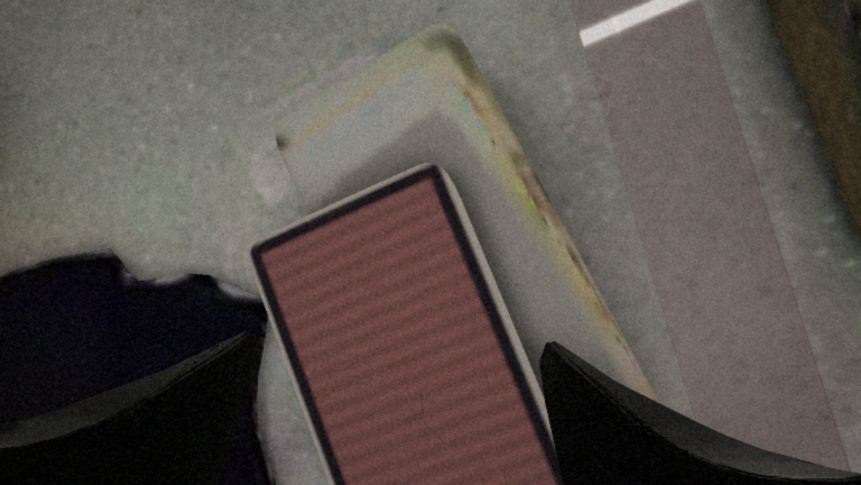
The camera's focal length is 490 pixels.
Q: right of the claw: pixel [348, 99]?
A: no
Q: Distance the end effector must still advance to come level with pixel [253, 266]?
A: around 0.042 m
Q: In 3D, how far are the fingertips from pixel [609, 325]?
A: around 0.076 m
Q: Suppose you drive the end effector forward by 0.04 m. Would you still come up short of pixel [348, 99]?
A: yes
